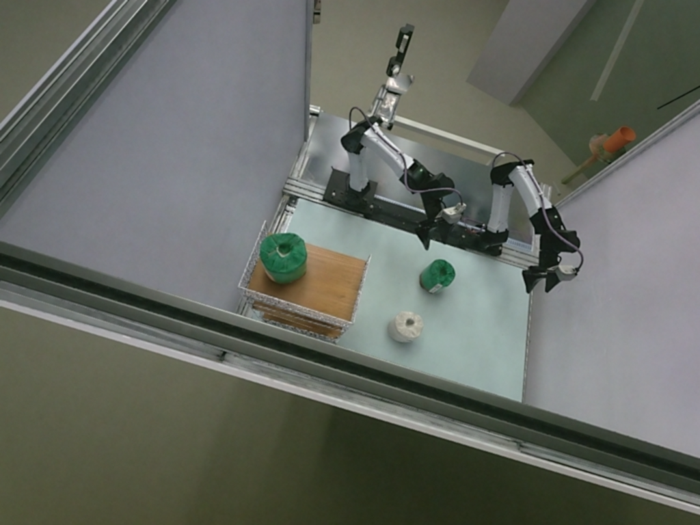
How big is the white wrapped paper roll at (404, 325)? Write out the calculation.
True size ≈ 11.1 cm
Endpoints: (395, 316), (416, 337)
Apparent size = √((416 - 395)² + (337 - 316)²) = 30 px
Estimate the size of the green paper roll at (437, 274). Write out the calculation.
True size ≈ 15.7 cm
Endpoints: (422, 288), (451, 264)
Apparent size = √((451 - 422)² + (288 - 264)²) = 38 px
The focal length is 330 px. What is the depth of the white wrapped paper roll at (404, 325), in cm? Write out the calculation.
Depth = focal length · true size / apparent size = 330 · 11.1 / 30 = 122.1 cm
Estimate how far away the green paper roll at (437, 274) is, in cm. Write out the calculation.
Depth = focal length · true size / apparent size = 330 · 15.7 / 38 = 136.3 cm
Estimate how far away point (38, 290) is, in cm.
25.9
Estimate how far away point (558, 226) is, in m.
1.11
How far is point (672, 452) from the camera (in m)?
0.28
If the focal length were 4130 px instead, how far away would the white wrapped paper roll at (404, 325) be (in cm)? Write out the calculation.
Depth = focal length · true size / apparent size = 4130 · 11.1 / 30 = 1528.1 cm
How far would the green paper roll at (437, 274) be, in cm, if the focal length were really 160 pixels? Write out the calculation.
Depth = focal length · true size / apparent size = 160 · 15.7 / 38 = 66.1 cm
